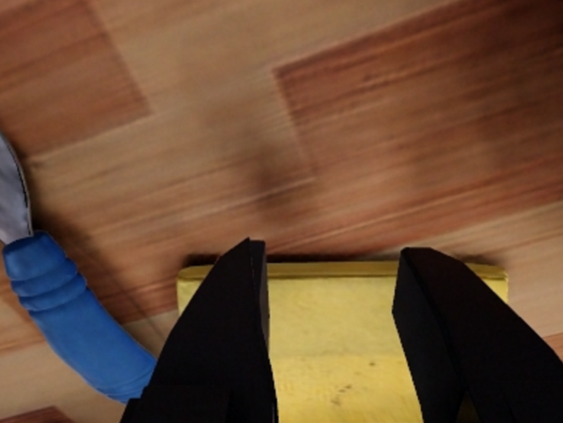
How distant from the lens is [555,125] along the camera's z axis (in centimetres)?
10.1

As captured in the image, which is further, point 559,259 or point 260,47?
point 559,259

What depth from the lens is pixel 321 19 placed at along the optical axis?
3.51 inches

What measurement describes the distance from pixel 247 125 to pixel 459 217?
65 millimetres

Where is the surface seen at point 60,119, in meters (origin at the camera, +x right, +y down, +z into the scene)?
(-0.053, -0.022, 0.102)

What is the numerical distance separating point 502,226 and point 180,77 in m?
0.097

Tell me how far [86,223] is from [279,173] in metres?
0.056

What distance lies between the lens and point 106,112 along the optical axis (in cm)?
10.1

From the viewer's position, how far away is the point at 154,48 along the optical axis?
0.306ft

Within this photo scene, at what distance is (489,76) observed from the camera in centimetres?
9.5

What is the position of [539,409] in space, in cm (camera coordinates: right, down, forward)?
(3.6, 2.7, 5.5)

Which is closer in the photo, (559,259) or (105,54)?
(105,54)

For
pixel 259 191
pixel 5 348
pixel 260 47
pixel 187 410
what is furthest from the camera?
pixel 5 348

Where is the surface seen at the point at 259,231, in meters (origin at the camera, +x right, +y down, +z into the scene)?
(-0.006, 0.006, 0.120)

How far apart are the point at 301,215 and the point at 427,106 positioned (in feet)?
0.143

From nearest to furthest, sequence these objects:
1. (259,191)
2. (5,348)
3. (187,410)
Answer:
(187,410) → (259,191) → (5,348)

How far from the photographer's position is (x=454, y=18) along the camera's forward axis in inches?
3.49

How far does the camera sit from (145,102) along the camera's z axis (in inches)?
3.93

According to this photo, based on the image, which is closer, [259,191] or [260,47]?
[260,47]

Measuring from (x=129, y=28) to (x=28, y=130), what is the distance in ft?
0.121

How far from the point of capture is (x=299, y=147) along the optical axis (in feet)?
0.346

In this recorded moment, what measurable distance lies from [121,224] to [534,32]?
114 millimetres

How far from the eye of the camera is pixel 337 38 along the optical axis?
0.299 ft
